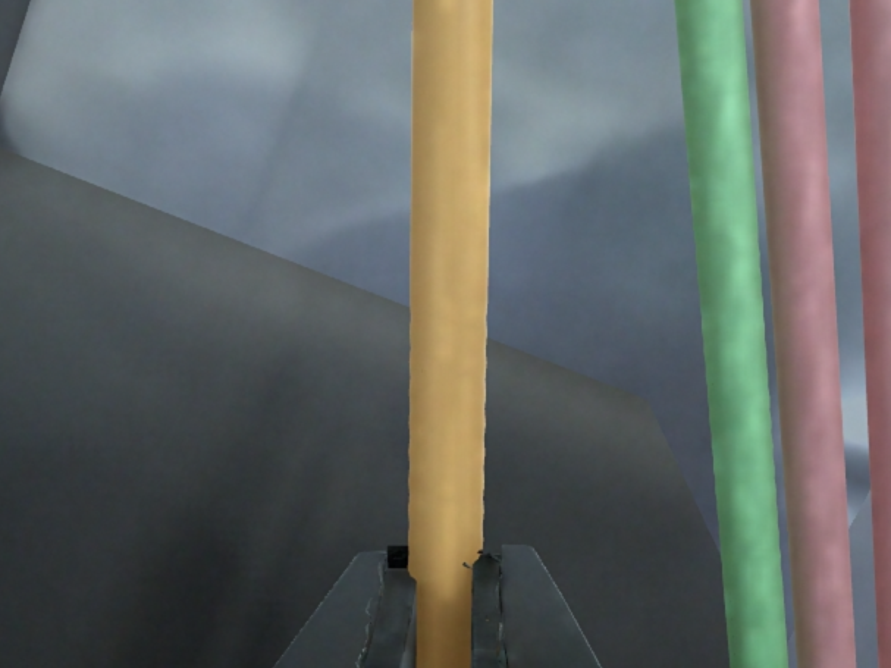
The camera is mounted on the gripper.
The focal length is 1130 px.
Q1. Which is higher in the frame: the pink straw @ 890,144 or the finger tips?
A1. the pink straw @ 890,144

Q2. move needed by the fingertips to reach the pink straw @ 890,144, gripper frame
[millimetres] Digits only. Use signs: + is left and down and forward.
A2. -39, -33, +23

